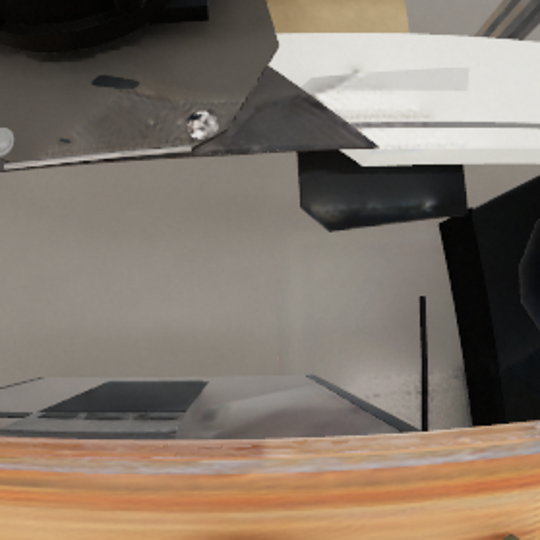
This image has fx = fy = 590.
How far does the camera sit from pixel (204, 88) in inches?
6.8 inches
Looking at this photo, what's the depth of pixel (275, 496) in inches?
7.0 inches
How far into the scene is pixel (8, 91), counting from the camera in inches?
6.7 inches
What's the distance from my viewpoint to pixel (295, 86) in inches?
7.0 inches
